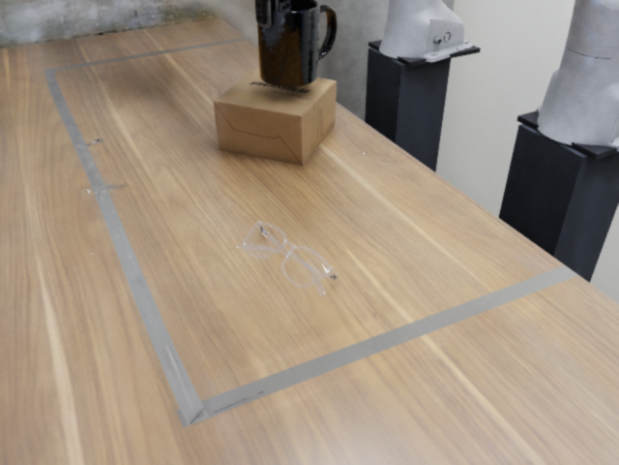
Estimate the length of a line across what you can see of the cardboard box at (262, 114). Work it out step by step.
Physical size ≈ 21.3 cm
Endpoints: (213, 107), (334, 125)
Apparent size = √((334 - 213)² + (125 - 107)²) = 122 px
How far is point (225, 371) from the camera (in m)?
0.545
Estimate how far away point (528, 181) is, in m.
1.013
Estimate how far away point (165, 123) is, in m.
1.016
